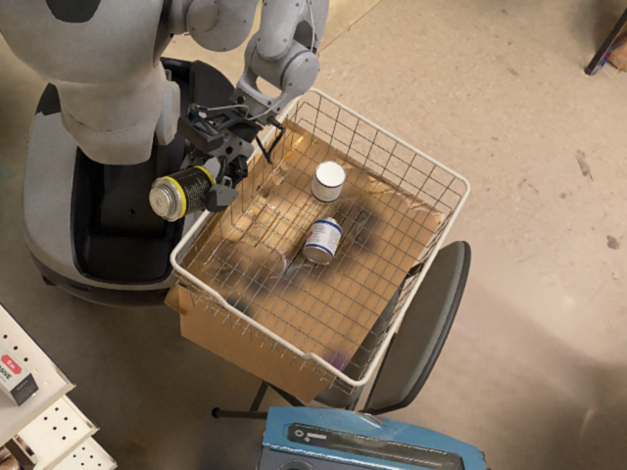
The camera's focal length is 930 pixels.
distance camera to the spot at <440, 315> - 200 cm
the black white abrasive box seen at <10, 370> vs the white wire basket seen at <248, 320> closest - the black white abrasive box
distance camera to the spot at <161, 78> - 197 cm
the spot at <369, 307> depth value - 203 cm
